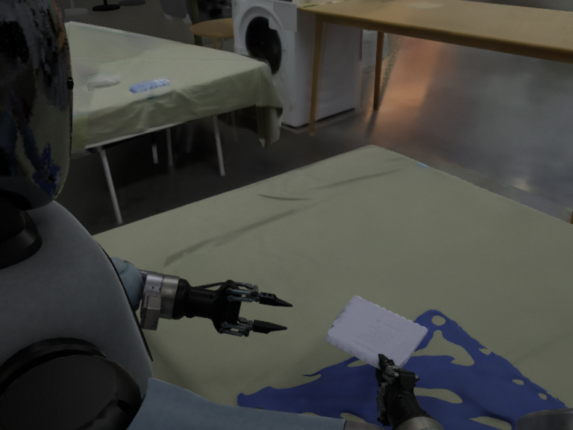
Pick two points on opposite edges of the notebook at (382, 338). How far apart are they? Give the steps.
Physical span ≈ 14.7 cm
Edges: (337, 315), (412, 353)
Span in pixels = √((412 - 337)² + (353 - 315)²) = 84 px
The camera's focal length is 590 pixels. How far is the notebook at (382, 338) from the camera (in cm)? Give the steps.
Depth = focal length × physical span / span in pixels = 590 × 14.7 / 84 = 103.2 cm
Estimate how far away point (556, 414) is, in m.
0.363
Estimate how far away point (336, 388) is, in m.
1.107
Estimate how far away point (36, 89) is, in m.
0.457
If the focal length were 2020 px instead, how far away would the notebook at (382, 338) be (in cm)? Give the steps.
Depth = focal length × physical span / span in pixels = 2020 × 14.7 / 84 = 353.5 cm
